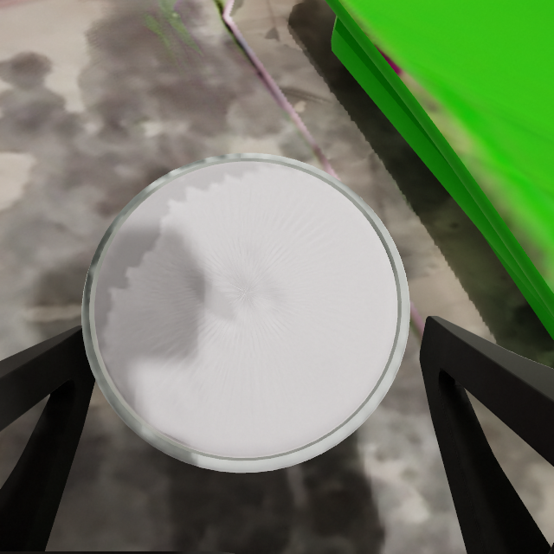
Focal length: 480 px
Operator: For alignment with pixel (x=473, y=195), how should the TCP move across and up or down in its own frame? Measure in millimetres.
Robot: 74 mm to the right; 18 mm up
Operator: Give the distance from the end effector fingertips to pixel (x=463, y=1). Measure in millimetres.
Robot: around 161 mm
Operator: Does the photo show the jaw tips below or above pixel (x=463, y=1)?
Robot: below
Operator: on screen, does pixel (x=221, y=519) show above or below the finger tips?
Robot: below
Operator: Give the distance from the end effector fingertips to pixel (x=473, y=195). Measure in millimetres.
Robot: around 97 mm
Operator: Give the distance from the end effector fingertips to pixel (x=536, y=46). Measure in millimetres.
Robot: around 158 mm
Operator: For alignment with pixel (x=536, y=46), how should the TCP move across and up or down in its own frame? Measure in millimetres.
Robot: 104 mm to the right; 62 mm up
